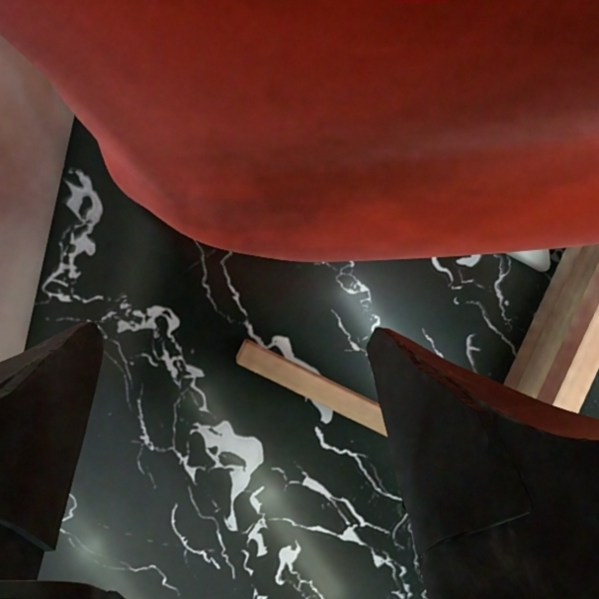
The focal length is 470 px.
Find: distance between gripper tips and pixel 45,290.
13.8 centimetres

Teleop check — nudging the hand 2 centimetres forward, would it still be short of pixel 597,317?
yes

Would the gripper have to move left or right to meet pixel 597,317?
right

